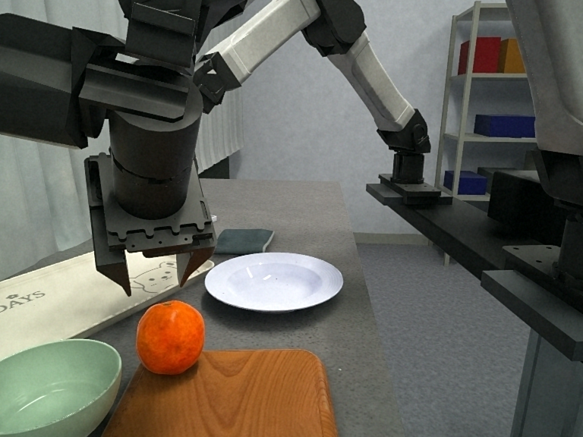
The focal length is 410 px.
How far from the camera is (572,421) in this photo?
0.682 meters

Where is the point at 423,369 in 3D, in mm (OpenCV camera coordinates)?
(576, 655, 1785)

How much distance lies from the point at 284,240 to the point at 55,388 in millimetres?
584

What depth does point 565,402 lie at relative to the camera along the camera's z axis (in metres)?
0.707

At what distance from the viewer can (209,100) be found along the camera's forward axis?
0.569 meters

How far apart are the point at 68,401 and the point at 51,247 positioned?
51.8cm

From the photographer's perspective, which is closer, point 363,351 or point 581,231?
point 581,231

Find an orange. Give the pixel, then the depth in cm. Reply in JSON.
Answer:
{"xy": [157, 347], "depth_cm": 42.5}

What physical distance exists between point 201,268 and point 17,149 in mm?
408

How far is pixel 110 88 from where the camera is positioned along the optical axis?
0.241 meters

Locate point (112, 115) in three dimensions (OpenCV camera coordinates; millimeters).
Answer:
(-106, -61, 244)

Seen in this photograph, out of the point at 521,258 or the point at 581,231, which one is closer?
the point at 581,231

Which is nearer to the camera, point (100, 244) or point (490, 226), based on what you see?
point (100, 244)

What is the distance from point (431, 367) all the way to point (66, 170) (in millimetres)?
1612

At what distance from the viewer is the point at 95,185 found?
34.3 cm

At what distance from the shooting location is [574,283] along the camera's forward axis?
14.64 inches

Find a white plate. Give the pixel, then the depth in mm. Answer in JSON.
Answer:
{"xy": [303, 275], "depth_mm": 725}

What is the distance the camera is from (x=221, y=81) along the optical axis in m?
0.572

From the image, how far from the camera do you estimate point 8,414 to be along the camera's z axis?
1.349 ft
